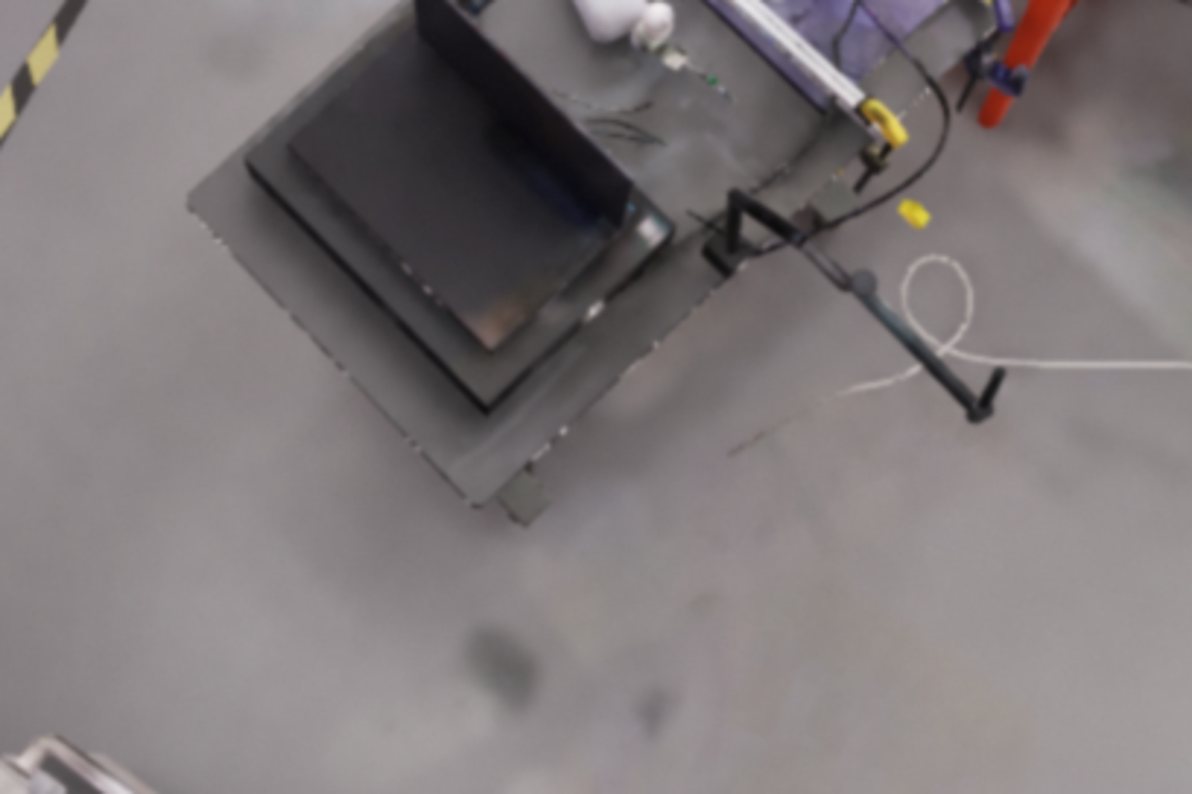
How wide does the open laptop computer located at column 512, row 214 measure (m)? Return JSON. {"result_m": 0.40}
Find the distance between the open laptop computer located at column 512, row 214 and the camera. I need it in m. Return JSON. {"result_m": 2.78}
